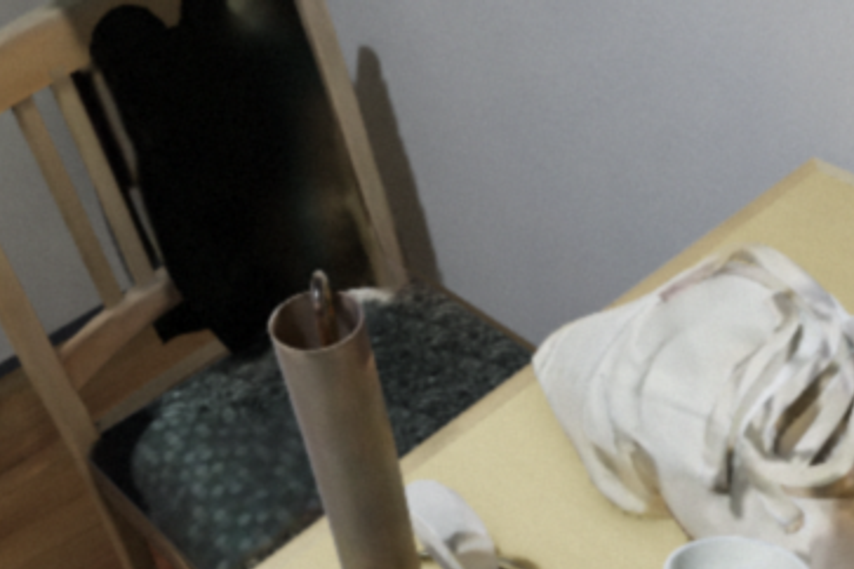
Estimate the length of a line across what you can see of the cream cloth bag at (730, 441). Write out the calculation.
Actual span ≈ 18.4 cm
Edges: (687, 535), (808, 272)
Apparent span = √((808 - 687)² + (535 - 272)²) = 289 px
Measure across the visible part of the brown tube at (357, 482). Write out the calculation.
Actual span ≈ 4.5 cm
Edges: (320, 494), (402, 470)
Apparent span = √((402 - 320)² + (494 - 470)²) = 85 px
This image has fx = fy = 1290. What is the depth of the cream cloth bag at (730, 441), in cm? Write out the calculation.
Distance = focal length × actual span / apparent span = 1290 × 18.4 / 289 = 82.1 cm
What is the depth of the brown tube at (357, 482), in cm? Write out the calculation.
Distance = focal length × actual span / apparent span = 1290 × 4.5 / 85 = 68.3 cm
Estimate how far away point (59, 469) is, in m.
2.095
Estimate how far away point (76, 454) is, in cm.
145.5
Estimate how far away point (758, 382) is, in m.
0.803
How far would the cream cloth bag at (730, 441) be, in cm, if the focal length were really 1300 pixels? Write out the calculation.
Distance = focal length × actual span / apparent span = 1300 × 18.4 / 289 = 82.8 cm
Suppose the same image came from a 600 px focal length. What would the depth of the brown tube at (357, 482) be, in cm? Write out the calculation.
Distance = focal length × actual span / apparent span = 600 × 4.5 / 85 = 31.8 cm
